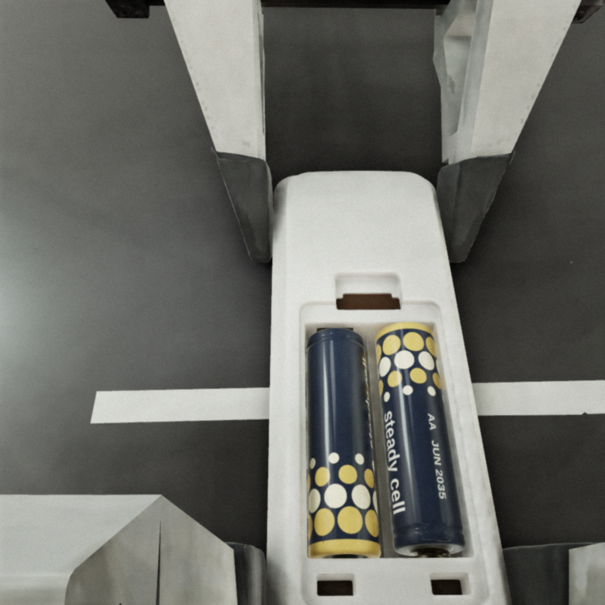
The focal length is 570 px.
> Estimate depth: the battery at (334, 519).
About 11.0 centimeters.
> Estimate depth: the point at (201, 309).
About 16.4 centimeters.
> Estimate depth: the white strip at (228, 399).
About 15.0 centimeters.
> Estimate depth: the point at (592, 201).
About 18.1 centimeters.
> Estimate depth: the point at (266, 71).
About 21.8 centimeters.
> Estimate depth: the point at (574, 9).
About 13.7 centimeters.
